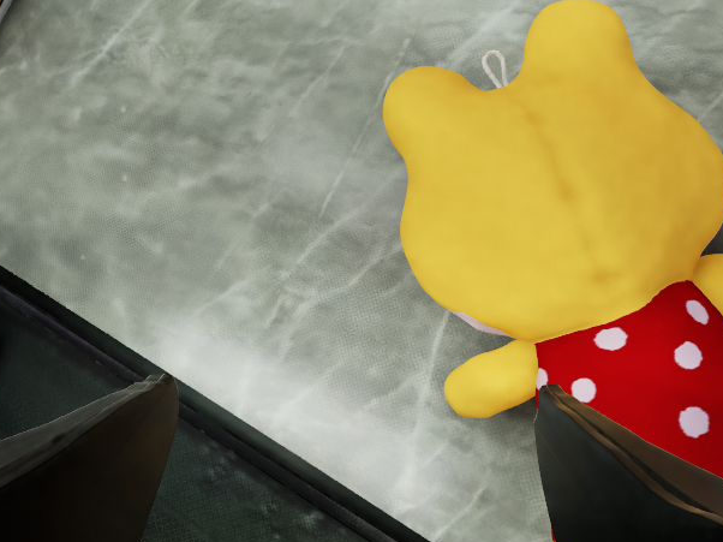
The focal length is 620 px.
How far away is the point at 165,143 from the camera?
1.166ft

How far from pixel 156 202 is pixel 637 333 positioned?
0.26 metres

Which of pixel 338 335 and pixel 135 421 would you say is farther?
pixel 338 335

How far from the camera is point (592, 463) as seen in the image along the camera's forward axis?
107 mm

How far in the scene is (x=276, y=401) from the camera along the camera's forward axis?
301 millimetres

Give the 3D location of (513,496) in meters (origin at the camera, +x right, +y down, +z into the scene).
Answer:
(0.064, 0.095, 0.259)

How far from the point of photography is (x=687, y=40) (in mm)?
274

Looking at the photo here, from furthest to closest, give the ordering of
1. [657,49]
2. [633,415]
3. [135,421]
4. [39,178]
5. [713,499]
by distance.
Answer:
[39,178]
[657,49]
[633,415]
[135,421]
[713,499]

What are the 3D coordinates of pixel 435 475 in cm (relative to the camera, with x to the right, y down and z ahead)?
(3.2, 9.0, 27.1)

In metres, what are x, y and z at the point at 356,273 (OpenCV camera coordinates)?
(-0.003, 0.001, 0.302)

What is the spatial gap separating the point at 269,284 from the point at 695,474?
0.810 feet

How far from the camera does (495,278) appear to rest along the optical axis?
0.692 feet

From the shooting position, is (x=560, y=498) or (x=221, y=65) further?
(x=221, y=65)

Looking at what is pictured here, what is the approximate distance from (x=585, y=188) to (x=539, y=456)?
0.293 feet

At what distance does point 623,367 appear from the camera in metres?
0.19

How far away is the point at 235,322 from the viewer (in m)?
0.32

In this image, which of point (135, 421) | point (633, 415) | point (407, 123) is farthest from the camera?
point (407, 123)

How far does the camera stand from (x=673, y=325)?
19.2 centimetres

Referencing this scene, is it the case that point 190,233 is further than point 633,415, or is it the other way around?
point 190,233

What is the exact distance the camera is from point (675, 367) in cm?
18.6

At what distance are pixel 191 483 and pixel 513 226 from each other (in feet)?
0.68

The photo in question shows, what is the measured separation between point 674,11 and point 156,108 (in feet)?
0.91

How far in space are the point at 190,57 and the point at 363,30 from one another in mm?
107
